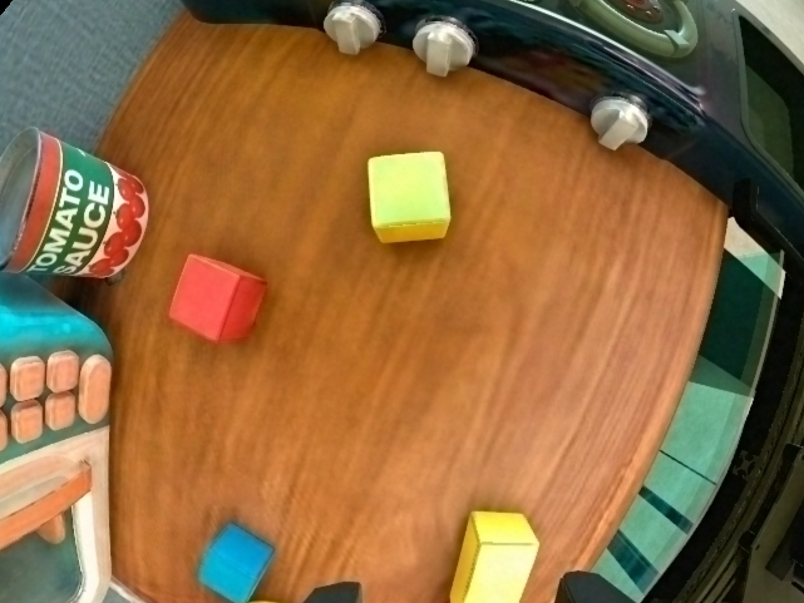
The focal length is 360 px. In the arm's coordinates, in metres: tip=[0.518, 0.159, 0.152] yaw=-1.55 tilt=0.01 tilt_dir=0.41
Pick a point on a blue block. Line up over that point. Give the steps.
Blue block: pixel (232, 571)
Spot straight below the gripper: (442, 476)
Offset right in the picture ~ -0.102 m
Offset up in the picture ~ -0.047 m
Picture right, in the arm's axes = (cos(yaw), sin(yaw)) = (cos(-1.55), sin(-1.55)) = (0.021, -1.000)
Picture up, in the arm's axes = (-sin(yaw), cos(yaw)) = (1.000, 0.021)
Move = offset right * picture right + offset up * picture up = -0.102 * (0.021, -1.000) + (-0.047) * (1.000, 0.021) = (-0.049, 0.101) m
Goal = tip + move = (0.518, 0.159) + (-0.049, 0.101) = (0.469, 0.260) m
Length of the move = sqrt((-0.049)**2 + 0.101**2) = 0.112 m
Lined up before moving (within 0.02 m)? 0.112 >= 0.02, so no
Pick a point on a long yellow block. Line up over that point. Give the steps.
Long yellow block: pixel (498, 557)
Spot straight below the gripper: (442, 476)
Offset right in the picture ~ 0.023 m
Offset up in the picture ~ -0.028 m
Picture right, in the arm's axes = (cos(yaw), sin(yaw)) = (cos(-1.55), sin(-1.55)) = (0.021, -1.000)
Picture up, in the arm's axes = (-sin(yaw), cos(yaw)) = (1.000, 0.021)
Move = offset right * picture right + offset up * picture up = 0.023 * (0.021, -1.000) + (-0.028) * (1.000, 0.021) = (-0.028, -0.024) m
Goal = tip + move = (0.518, 0.159) + (-0.028, -0.024) = (0.490, 0.135) m
Length of the move = sqrt((-0.028)**2 + (-0.024)**2) = 0.037 m
Lined up before moving (within 0.02 m)? 0.037 >= 0.02, so no
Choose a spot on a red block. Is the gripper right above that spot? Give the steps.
Red block: pixel (225, 314)
Spot straight below the gripper: (442, 476)
Offset right in the picture ~ -0.087 m
Offset up in the picture ~ 0.077 m
Picture right, in the arm's axes = (cos(yaw), sin(yaw)) = (cos(-1.55), sin(-1.55)) = (0.021, -1.000)
Picture up, in the arm's axes = (-sin(yaw), cos(yaw)) = (1.000, 0.021)
Move = offset right * picture right + offset up * picture up = -0.087 * (0.021, -1.000) + 0.077 * (1.000, 0.021) = (0.075, 0.089) m
Goal = tip + move = (0.518, 0.159) + (0.075, 0.089) = (0.593, 0.248) m
Length of the move = sqrt(0.075**2 + 0.089**2) = 0.116 m
Lined up (within 0.02 m)? 0.116 >= 0.02, so no
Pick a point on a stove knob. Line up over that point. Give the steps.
Stove knob: pixel (339, 23)
Spot straight below the gripper: (442, 476)
Offset right in the picture ~ -0.048 m
Offset up in the picture ~ 0.215 m
Picture right, in the arm's axes = (cos(yaw), sin(yaw)) = (cos(-1.55), sin(-1.55)) = (0.021, -1.000)
Picture up, in the arm's axes = (-sin(yaw), cos(yaw)) = (1.000, 0.021)
Move = offset right * picture right + offset up * picture up = -0.048 * (0.021, -1.000) + 0.215 * (1.000, 0.021) = (0.214, 0.053) m
Goal = tip + move = (0.518, 0.159) + (0.214, 0.053) = (0.732, 0.212) m
Length of the move = sqrt(0.214**2 + 0.053**2) = 0.220 m
Lined up before moving (within 0.02 m)? 0.220 >= 0.02, so no
